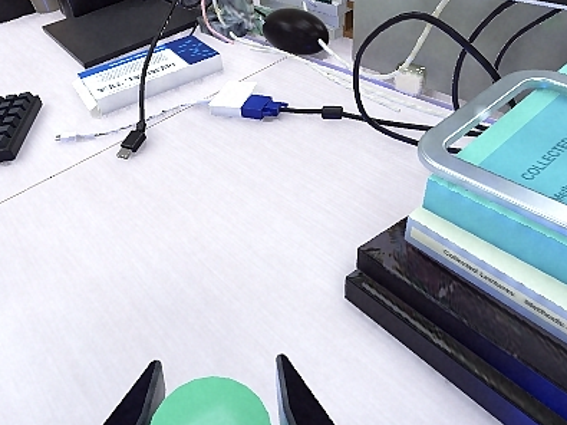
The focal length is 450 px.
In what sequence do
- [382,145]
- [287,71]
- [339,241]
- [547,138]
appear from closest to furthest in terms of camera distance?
[547,138]
[339,241]
[382,145]
[287,71]

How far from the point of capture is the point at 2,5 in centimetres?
86.5

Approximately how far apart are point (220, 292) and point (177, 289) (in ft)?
0.117

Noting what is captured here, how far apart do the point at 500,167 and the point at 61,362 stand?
12.62 inches

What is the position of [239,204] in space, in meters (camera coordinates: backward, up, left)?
(-0.419, 0.008, 0.044)

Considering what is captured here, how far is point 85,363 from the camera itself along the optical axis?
1.007ft

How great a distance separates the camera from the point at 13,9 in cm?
88.1

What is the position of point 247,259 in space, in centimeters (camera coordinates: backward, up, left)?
(-36.9, -3.8, 3.2)

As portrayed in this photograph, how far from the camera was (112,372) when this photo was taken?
0.988 feet

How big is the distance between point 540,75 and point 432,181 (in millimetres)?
140

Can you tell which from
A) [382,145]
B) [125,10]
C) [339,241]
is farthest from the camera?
[125,10]

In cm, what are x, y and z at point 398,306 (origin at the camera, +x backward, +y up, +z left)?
(-29.8, -6.0, -7.2)

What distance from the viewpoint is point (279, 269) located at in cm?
36.0

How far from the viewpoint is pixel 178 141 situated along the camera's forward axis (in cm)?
50.5

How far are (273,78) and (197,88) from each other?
10.4 centimetres

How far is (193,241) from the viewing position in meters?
0.388

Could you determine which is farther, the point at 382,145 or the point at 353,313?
the point at 382,145

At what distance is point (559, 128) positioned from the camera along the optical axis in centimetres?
30.8

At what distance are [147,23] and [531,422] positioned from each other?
77.9cm

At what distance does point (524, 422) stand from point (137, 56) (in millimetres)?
613

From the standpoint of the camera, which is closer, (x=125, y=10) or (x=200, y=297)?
(x=200, y=297)

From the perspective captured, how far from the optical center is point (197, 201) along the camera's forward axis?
426 mm
